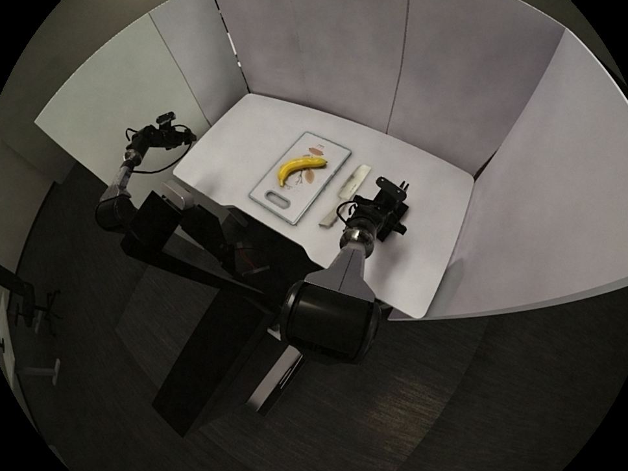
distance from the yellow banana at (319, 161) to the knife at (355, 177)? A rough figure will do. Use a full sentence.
Measured in 3D, the distance from the yellow banana at (319, 161) to the knife at (355, 177) is 0.14m.
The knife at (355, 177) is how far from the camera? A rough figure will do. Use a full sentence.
The distance from the camera to the knife at (355, 177) comes out to 0.81m.
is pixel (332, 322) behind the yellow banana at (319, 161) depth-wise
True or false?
false
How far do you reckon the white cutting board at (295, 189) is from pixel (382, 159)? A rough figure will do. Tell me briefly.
Straight-line distance, the white cutting board at (295, 189) to pixel (382, 159): 0.34m.
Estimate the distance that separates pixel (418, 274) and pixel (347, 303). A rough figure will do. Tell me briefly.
A string stretched from pixel (418, 274) to pixel (347, 303) would measure 0.53m.
